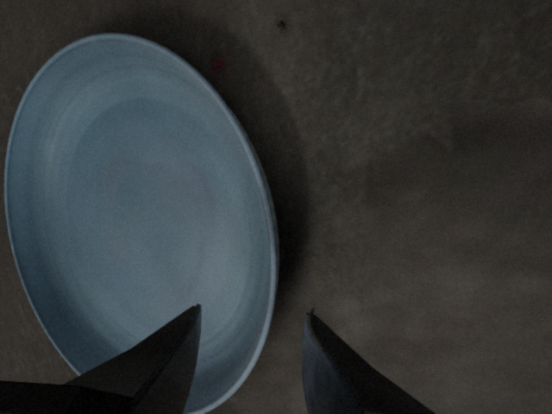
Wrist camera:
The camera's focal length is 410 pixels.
Pixel (354, 145): less than 10 in from camera? Yes or no?
Yes
how far away is pixel (223, 197) from the camera in this shot
Use inches. Roughly is fine.
Close to 8 in.
How far is pixel (546, 310) from where the picture was taken? Use inches. Roughly is fine.
Somewhere near 6 in.
How far does the camera sit from pixel (171, 381)? Use inches. Roughly is fine.
I'd estimate 4 in.
What's the camera depth reading for pixel (168, 236)? Use inches. Roughly is fine.
I'd say 9 in.
